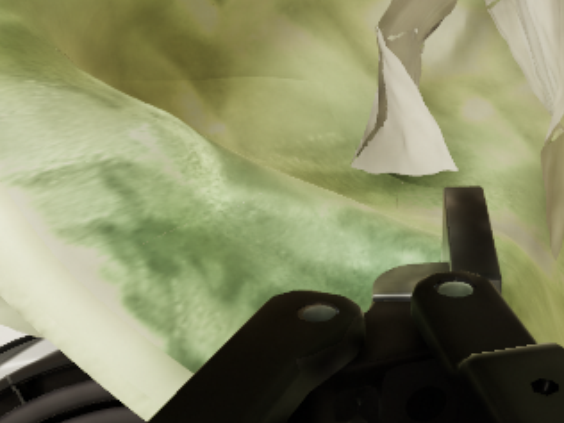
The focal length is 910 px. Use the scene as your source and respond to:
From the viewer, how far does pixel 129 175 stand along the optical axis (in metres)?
0.178

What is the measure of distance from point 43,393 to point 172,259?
0.719ft

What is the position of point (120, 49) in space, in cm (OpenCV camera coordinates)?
(-4.6, -4.7, 26.6)

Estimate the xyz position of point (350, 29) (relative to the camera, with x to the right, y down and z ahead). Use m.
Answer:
(0.024, -0.064, 0.314)

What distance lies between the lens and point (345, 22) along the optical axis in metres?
0.314

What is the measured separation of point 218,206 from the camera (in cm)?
19.3

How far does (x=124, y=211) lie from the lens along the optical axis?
0.573ft

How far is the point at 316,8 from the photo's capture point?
1.016ft

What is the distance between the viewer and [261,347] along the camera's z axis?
0.361 feet

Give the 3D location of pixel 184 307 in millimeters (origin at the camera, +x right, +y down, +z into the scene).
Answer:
(-18, 18, 175)

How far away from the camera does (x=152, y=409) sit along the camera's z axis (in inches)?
6.60

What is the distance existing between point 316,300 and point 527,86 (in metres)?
0.236

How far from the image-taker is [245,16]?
0.294 m

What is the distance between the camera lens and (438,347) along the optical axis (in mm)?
109
